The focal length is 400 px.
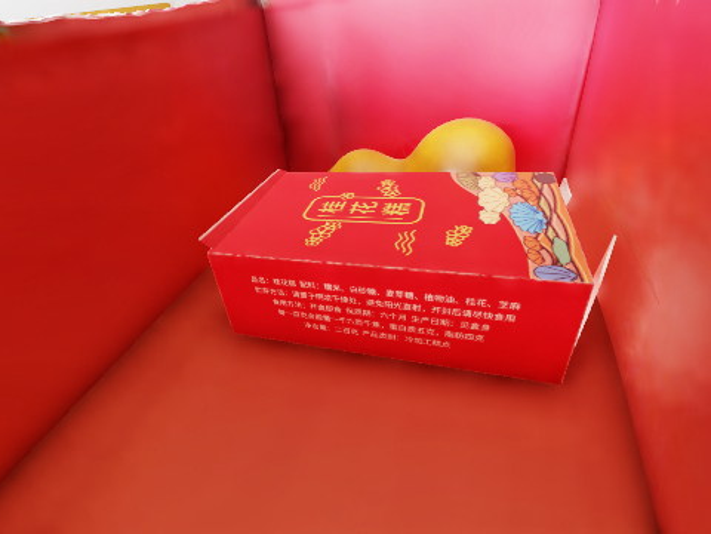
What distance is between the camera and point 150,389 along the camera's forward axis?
0.139 meters

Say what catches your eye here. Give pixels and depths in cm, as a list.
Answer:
- small red printed box (391, 257): 12.7 cm

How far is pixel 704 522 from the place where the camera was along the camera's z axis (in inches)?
3.34

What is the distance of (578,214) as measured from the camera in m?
0.205

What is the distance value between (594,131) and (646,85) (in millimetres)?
56

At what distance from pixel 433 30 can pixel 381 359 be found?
177 mm

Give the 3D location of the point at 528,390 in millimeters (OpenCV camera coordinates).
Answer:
(53, 39, 133)

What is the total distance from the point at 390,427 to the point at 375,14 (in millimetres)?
209

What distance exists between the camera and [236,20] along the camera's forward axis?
20.8 centimetres

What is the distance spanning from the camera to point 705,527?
8.4cm

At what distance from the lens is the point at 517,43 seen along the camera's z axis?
8.39 inches

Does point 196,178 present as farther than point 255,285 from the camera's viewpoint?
Yes

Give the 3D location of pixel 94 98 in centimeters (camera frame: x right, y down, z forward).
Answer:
(-9.4, -6.0, 13.3)

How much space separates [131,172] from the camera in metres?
0.151

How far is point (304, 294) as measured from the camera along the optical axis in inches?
5.42

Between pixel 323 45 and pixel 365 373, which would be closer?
pixel 365 373

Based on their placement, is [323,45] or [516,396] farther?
[323,45]

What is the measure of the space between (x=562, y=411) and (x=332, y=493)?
0.236 ft
